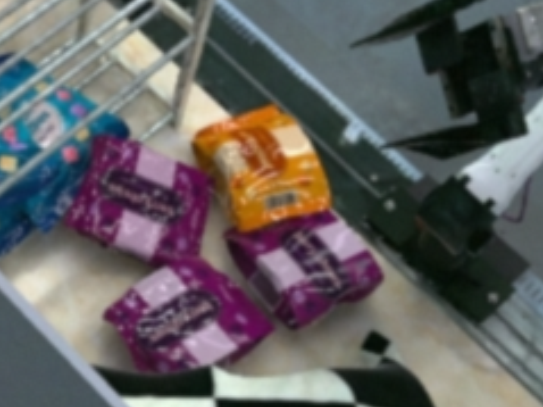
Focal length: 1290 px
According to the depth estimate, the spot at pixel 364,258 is 1.58 m from the camera.
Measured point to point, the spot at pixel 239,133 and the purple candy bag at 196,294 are 0.25 m apart.
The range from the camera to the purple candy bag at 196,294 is 1.50 m.
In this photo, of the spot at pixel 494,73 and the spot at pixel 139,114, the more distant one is the spot at pixel 139,114.
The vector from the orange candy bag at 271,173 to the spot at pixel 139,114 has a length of 0.21 m.
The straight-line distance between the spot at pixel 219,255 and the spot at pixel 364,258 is 0.18 m.
